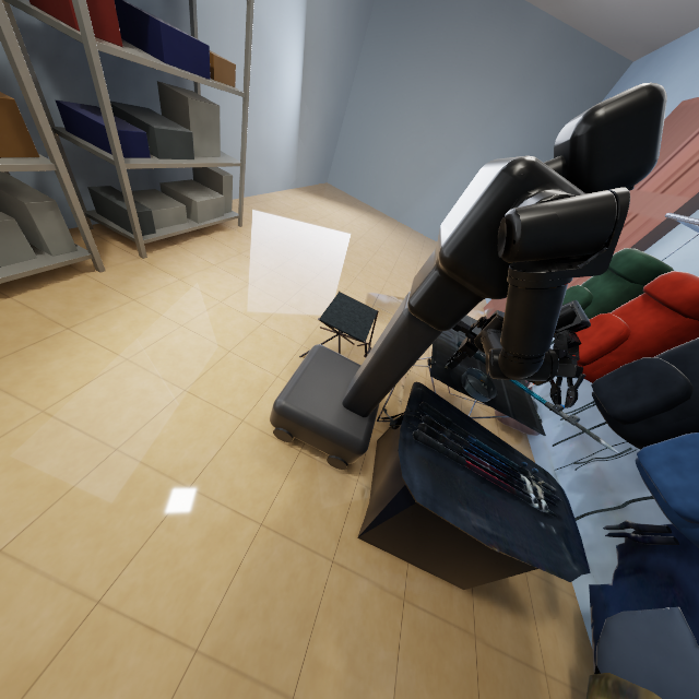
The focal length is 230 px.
depth reading for the grey bowl seen at (x=471, y=381) - 1051 mm
farther from camera (pixel (x=594, y=384) vs pixel (x=255, y=549)) - pixel (x=594, y=384)
distance from camera to the black box seen at (x=438, y=533) - 801 mm
pixel (x=113, y=484) distance from lens - 808 mm
the long slender rod seen at (x=429, y=433) distance to camera - 852 mm
